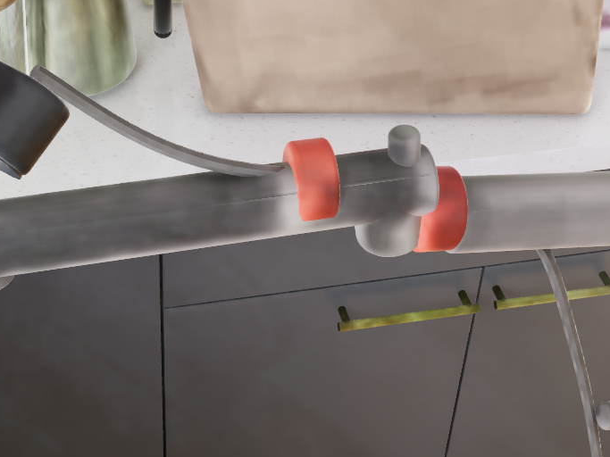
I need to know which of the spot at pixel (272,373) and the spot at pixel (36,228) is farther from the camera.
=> the spot at pixel (272,373)
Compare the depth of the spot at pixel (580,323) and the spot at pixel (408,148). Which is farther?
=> the spot at pixel (580,323)
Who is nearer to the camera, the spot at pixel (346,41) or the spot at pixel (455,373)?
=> the spot at pixel (346,41)
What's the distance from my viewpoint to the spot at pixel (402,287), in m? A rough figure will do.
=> 1.5 m
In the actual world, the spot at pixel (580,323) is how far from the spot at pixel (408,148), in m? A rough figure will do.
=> 1.1 m
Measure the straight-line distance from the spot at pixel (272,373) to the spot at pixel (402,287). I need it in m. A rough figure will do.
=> 0.2 m
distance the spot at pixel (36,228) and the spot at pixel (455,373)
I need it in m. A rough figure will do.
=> 1.2 m
